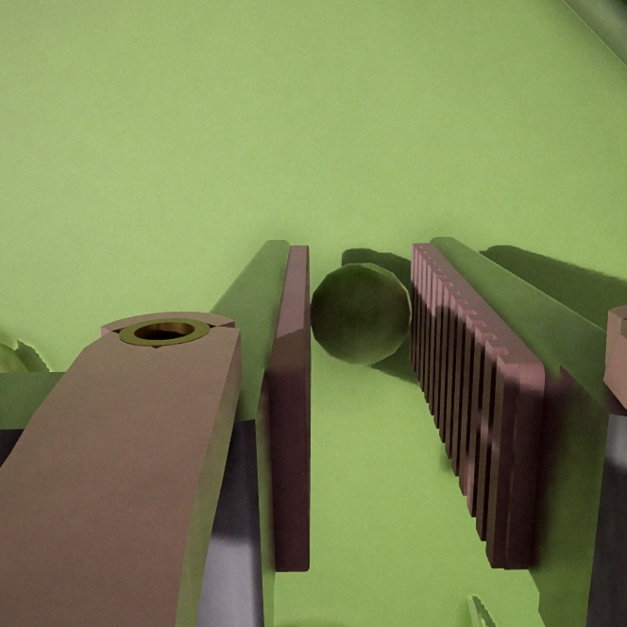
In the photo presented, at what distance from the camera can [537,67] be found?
12.5 centimetres

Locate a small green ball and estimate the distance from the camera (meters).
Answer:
[374,297], 0.106 meters

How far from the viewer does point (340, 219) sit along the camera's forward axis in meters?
0.128

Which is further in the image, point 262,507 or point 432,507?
point 432,507

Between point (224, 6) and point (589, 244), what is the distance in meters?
0.080

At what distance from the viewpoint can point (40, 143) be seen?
12.7 cm

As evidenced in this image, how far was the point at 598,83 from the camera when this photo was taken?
0.412 ft

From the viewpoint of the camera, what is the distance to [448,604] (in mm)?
137

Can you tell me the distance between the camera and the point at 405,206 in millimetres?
128

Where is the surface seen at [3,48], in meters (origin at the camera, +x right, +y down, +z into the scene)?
(-0.057, -0.048, 0.125)

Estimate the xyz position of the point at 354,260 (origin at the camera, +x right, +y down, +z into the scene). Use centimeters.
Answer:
(0.8, -1.0, 12.9)

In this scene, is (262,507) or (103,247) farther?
(103,247)

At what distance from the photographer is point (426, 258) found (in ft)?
0.323

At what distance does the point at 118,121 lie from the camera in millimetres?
126

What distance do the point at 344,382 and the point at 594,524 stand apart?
87 mm

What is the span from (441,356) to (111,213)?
2.87 inches

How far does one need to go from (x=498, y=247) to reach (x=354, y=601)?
0.075 m

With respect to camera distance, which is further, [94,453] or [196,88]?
[196,88]
